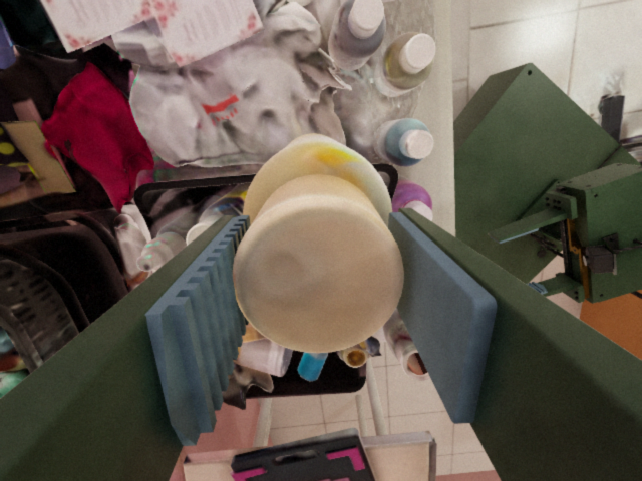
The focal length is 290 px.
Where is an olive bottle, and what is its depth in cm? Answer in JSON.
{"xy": [405, 81], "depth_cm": 31.9}
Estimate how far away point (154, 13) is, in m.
0.310
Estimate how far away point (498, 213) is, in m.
0.935
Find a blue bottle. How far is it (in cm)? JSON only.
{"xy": [397, 129], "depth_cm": 33.9}
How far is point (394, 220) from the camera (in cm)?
7.5
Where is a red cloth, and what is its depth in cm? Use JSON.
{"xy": [110, 140], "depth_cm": 36.1}
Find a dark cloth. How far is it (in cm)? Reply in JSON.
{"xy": [34, 89], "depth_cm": 36.9}
